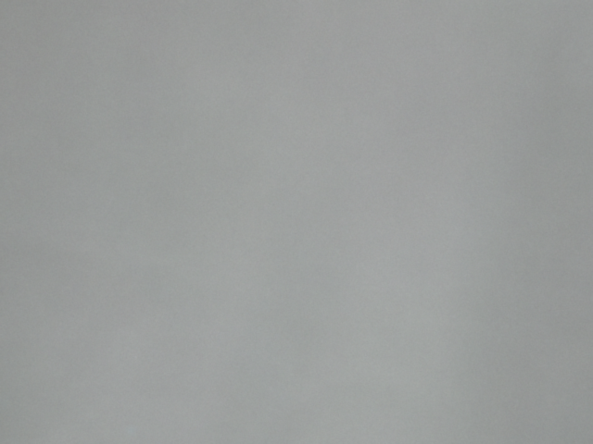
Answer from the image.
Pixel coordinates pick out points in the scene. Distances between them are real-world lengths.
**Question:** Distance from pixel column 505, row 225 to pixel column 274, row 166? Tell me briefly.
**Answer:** Straight line: 167 millimeters.

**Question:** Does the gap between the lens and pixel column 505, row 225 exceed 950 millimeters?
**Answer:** No.

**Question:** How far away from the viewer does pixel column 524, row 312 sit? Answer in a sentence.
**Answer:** The camera is 431 millimeters from pixel column 524, row 312.

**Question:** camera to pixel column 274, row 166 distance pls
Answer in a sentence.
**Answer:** I'd estimate 415 millimeters.

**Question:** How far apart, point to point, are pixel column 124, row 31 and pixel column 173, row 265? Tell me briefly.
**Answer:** About 158 millimeters, straight-line.

